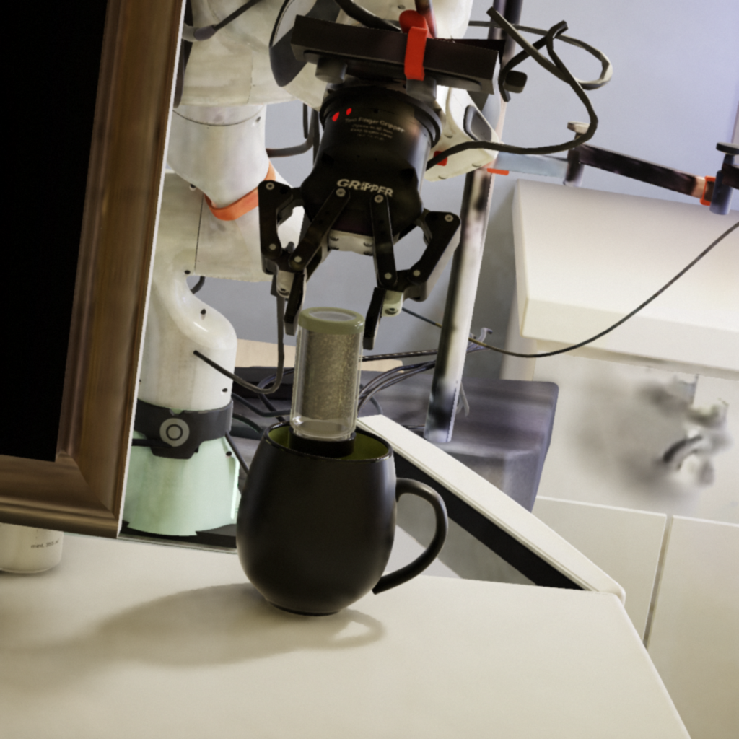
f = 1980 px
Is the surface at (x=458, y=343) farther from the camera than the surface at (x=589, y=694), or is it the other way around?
The surface at (x=458, y=343).

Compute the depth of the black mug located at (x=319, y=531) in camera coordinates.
4.2 ft.

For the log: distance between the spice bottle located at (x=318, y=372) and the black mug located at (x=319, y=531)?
0.3 ft.

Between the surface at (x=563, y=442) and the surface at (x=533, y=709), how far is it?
5.6 ft.

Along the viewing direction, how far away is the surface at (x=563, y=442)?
9.5 ft.

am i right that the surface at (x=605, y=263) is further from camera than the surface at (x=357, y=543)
Yes.

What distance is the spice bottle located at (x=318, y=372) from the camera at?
4.2 ft.

